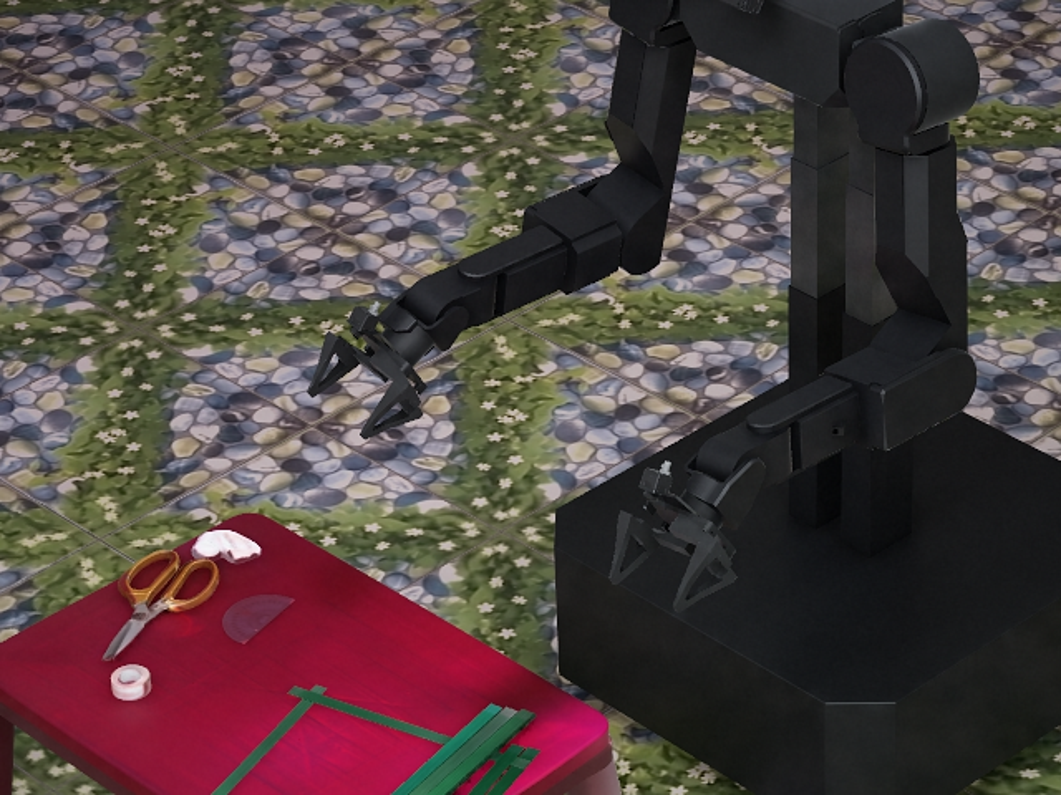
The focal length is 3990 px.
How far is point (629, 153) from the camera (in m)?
4.986
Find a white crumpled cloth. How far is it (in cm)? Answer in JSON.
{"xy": [232, 545], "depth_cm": 474.4}
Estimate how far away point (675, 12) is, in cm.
478.4
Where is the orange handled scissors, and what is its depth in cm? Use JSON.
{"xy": [138, 620], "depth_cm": 462.5}
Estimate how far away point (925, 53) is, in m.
4.525
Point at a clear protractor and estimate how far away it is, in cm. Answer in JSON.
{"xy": [241, 620], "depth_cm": 462.9}
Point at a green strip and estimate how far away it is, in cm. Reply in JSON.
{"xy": [426, 770], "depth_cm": 435.9}
